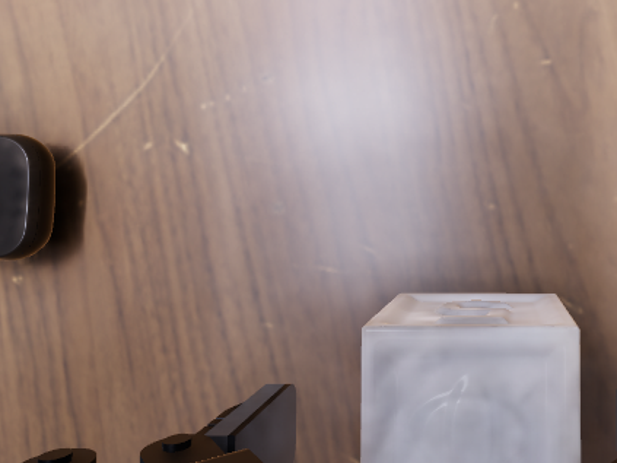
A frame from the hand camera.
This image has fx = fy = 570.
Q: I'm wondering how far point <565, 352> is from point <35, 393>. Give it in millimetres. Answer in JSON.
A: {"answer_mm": 186}
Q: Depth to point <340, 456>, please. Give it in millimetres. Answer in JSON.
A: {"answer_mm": 204}
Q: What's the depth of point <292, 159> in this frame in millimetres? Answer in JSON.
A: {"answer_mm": 205}
